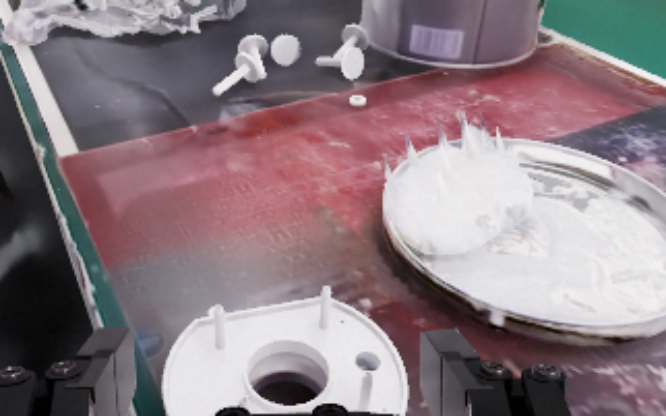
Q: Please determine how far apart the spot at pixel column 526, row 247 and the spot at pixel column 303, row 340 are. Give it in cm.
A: approx. 13.2 centimeters
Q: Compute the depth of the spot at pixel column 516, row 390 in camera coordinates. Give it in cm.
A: approx. 13.5 centimeters
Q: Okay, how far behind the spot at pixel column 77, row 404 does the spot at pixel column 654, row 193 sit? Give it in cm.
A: approx. 20.6 centimeters
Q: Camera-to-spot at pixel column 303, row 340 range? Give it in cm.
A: approx. 20.4 centimeters
